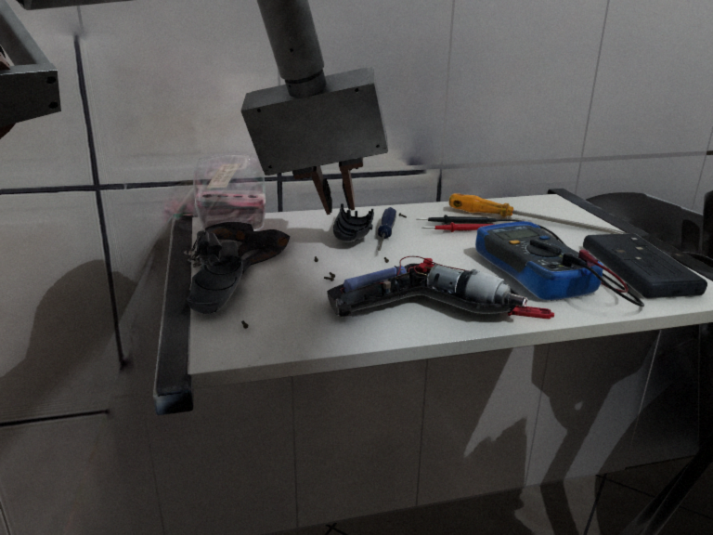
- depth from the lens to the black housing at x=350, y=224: 31.4 inches.
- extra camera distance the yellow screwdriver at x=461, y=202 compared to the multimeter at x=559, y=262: 8.8 inches.
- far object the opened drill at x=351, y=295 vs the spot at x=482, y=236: The spot at x=482, y=236.
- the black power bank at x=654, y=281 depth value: 24.1 inches.
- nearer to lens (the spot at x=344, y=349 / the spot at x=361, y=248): The spot at x=344, y=349.
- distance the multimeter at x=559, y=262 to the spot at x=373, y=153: 9.1 inches.
